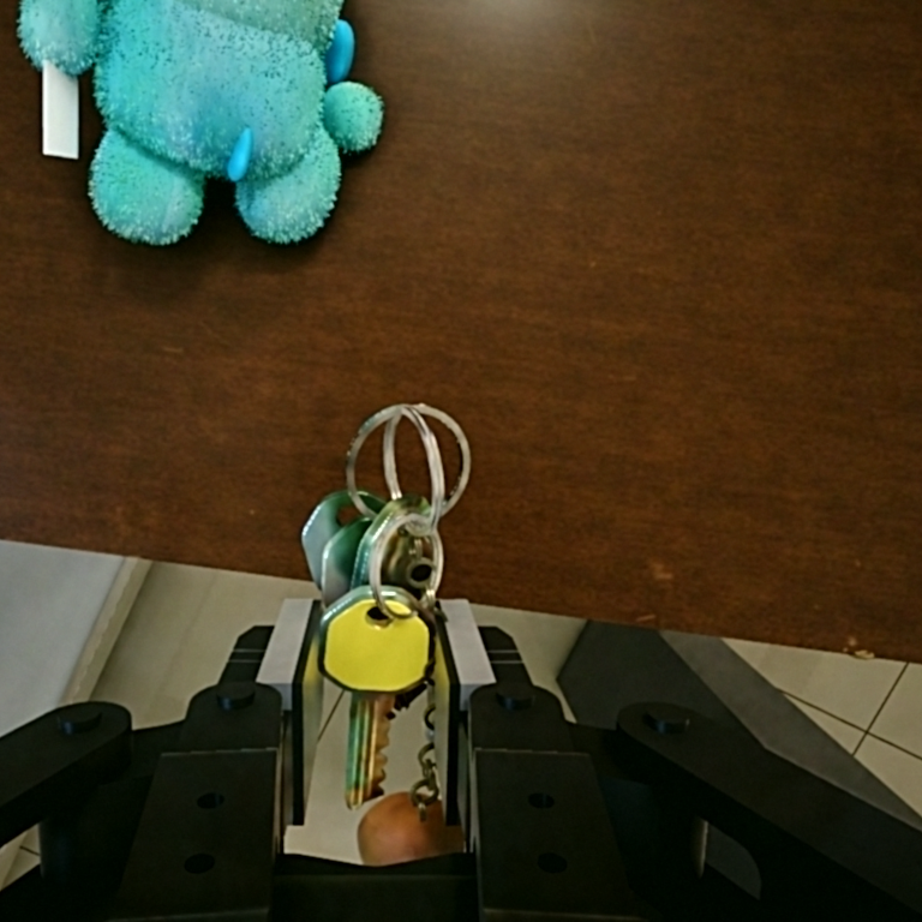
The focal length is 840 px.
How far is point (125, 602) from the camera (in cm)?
96.4
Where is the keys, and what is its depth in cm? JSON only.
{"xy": [393, 568], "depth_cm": 14.3}
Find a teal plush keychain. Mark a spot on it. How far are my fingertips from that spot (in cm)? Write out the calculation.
Where the fingertips would meet: at (375, 665), depth ≈ 14.8 cm
Teal plush keychain: at (263, 81), depth ≈ 20.1 cm
Ahead = object depth - fingertip depth = 20.1 - 14.8 = 5.3 cm
Right of the fingertips ≈ -2.8 cm
Down from the fingertips ≈ -12.7 cm
Total distance = sqrt(ahead^2 + right^2 + down^2) = sqrt(5.3^2 + (-2.8)^2 + (-12.7)^2) = 14.0 cm
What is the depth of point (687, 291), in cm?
24.6
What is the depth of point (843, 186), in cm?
24.2
